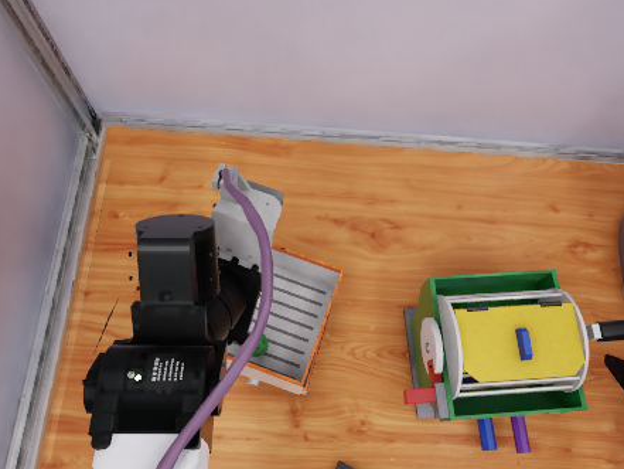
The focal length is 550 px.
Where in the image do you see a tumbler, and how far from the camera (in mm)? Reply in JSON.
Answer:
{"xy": [510, 346], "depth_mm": 599}

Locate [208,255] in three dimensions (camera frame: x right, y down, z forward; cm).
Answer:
(-7.6, 1.6, 40.5)

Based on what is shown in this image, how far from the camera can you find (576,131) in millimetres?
873

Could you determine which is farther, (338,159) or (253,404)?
(338,159)

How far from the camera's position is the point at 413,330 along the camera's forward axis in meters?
0.76

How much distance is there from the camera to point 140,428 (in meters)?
0.33

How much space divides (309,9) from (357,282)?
0.38 meters

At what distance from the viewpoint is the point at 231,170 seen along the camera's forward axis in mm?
466

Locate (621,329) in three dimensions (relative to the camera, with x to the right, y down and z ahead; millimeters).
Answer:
(343, 105, 608)

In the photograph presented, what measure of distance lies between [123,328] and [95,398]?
1.513ft

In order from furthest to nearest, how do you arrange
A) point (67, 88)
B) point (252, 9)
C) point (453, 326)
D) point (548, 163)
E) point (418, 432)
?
point (548, 163)
point (67, 88)
point (418, 432)
point (252, 9)
point (453, 326)

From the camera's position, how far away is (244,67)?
774 millimetres

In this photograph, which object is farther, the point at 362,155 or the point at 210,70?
the point at 362,155

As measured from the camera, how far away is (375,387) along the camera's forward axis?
75.7 cm

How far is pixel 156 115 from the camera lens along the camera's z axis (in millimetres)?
902

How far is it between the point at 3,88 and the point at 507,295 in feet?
2.19

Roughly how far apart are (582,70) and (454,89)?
165mm

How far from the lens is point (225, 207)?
47.7 cm
